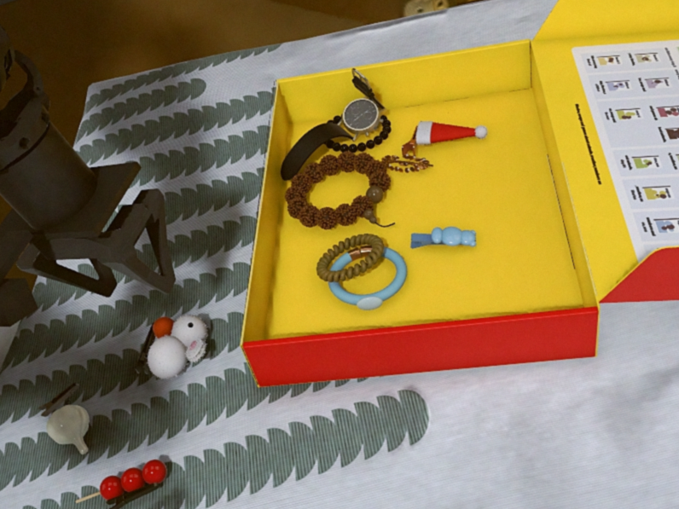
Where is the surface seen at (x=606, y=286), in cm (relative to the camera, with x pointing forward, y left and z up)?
(54.4, -18.6, -2.3)

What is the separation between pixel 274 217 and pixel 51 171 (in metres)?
0.252

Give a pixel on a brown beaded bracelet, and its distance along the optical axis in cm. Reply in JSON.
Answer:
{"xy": [296, 193], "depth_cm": 73.2}

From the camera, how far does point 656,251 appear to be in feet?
1.627

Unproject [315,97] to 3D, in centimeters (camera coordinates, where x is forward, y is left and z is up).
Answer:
(81.3, 2.5, 16.4)

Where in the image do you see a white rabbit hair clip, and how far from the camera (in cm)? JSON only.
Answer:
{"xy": [183, 341], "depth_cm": 64.8}

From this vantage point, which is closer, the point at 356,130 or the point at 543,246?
the point at 543,246

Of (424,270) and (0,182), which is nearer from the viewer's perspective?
(0,182)

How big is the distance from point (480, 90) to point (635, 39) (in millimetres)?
153

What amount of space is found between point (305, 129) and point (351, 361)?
12.93 inches

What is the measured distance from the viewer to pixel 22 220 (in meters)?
0.553

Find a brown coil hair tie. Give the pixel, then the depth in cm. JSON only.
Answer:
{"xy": [369, 240], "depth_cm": 67.4}

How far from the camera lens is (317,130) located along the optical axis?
765 mm

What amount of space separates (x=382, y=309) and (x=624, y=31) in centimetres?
36.7

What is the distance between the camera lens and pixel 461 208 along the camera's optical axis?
27.61 inches

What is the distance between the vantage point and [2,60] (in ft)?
1.545

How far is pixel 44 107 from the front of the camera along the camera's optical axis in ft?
1.692

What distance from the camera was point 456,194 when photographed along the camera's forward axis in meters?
0.714

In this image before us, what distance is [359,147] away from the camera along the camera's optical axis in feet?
2.548

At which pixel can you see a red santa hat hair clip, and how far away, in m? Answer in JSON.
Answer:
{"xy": [431, 131], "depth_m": 0.757}

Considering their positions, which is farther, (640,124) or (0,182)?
(640,124)

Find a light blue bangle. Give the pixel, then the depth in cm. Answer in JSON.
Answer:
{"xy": [374, 297], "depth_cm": 63.4}

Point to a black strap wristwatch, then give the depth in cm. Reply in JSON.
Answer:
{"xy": [353, 120], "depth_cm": 79.4}
